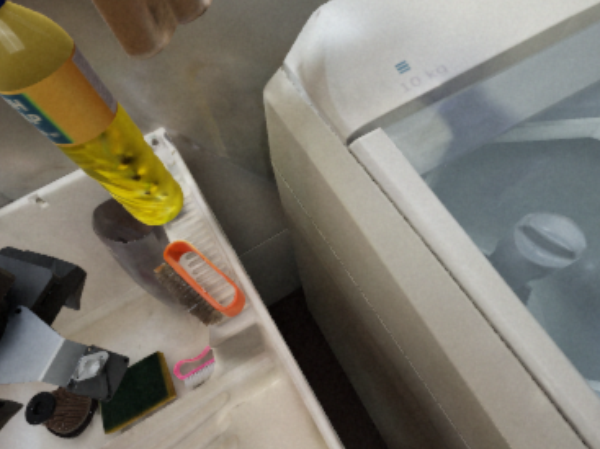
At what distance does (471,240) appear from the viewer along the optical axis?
244 mm

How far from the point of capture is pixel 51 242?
41.7 centimetres

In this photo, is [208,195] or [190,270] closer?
[190,270]

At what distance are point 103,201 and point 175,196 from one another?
0.166m

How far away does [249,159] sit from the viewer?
0.547m

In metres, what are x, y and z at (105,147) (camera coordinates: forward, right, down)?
(0.244, -0.162, -0.062)

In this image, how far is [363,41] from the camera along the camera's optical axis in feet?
1.020

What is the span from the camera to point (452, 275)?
237 mm

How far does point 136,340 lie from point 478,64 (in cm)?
63.5

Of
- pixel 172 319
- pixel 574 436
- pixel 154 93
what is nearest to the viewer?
pixel 574 436

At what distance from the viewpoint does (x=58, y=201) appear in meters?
0.386

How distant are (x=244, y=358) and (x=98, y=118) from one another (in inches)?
10.63

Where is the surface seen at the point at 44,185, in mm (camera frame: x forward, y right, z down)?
(376, -334, -49)

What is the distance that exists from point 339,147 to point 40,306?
265 millimetres

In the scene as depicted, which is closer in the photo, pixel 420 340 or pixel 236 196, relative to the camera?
pixel 420 340

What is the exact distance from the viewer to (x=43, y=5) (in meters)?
0.272

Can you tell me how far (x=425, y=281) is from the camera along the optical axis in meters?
0.243
